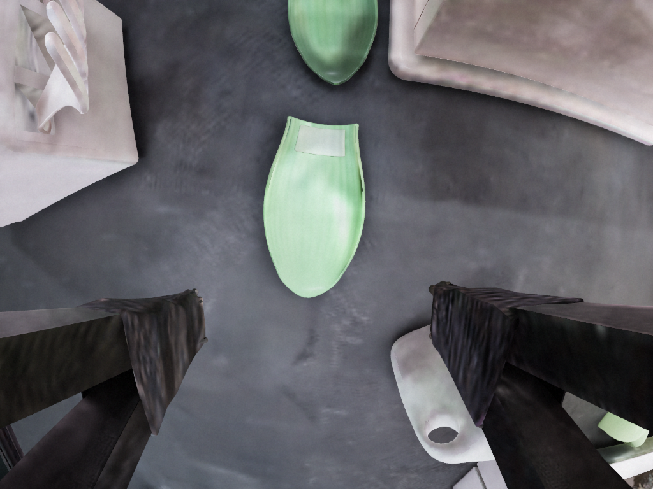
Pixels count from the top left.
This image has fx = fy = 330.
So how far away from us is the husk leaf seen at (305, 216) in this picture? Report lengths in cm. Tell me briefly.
Roughly 12.3 centimetres.

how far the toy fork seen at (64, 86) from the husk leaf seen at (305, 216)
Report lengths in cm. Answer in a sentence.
The distance is about 9.0 centimetres.

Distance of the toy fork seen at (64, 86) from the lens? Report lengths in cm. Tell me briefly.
Estimated at 5.0 centimetres.

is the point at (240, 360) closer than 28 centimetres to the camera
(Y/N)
Y.

